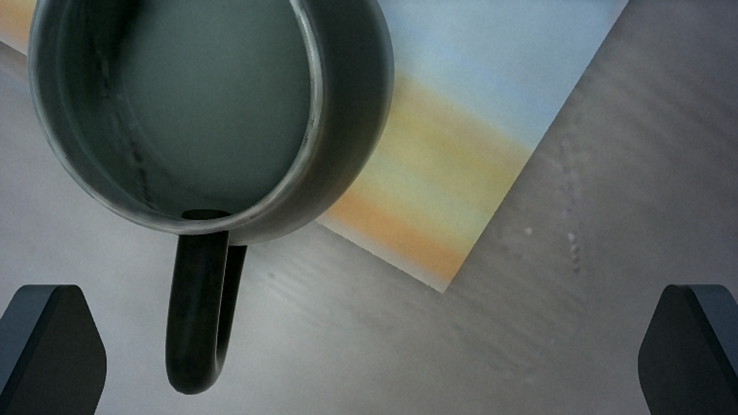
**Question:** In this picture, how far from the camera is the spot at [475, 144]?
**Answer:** 20.8cm

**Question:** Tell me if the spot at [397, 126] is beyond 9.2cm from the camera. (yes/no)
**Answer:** Yes

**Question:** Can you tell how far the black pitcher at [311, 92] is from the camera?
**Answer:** 13.3cm

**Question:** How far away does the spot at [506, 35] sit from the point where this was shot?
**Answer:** 20.0cm

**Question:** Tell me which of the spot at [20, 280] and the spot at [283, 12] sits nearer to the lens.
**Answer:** The spot at [283, 12]

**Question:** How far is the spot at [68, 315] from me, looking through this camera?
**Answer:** 9.4cm

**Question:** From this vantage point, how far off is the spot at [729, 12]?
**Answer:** 20.1cm

